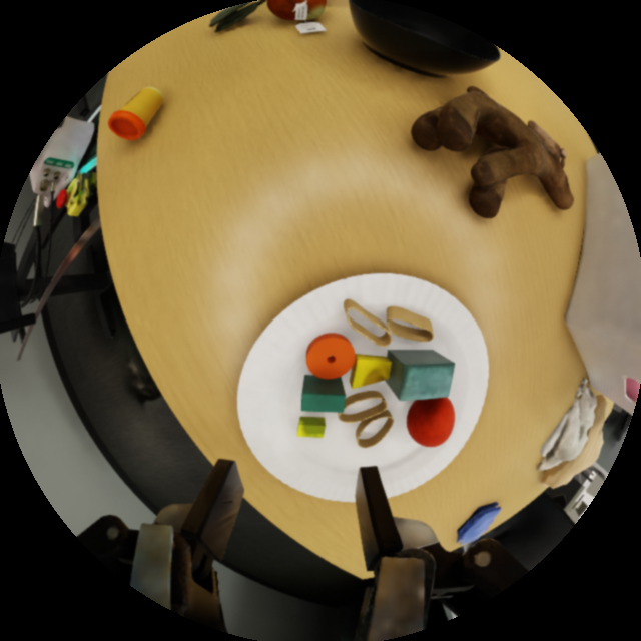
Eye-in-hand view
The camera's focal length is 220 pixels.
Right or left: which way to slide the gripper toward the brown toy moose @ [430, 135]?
right
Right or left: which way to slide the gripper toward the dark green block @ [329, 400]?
right
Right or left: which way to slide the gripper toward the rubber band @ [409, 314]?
right
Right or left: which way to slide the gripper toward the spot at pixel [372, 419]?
right
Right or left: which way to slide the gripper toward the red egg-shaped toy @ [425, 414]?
right
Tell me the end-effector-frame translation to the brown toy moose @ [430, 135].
right by 9.2 cm, up by 19.4 cm, forward by 7.2 cm
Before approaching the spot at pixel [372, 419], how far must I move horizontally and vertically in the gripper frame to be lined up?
right by 5.2 cm, down by 3.4 cm
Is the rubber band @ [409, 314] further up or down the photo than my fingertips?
up
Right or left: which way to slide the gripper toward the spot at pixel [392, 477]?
right
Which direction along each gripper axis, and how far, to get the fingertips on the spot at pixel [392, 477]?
right by 8.3 cm, down by 11.4 cm, forward by 9.1 cm
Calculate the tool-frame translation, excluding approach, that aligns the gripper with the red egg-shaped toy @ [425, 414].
right by 8.7 cm, down by 1.7 cm
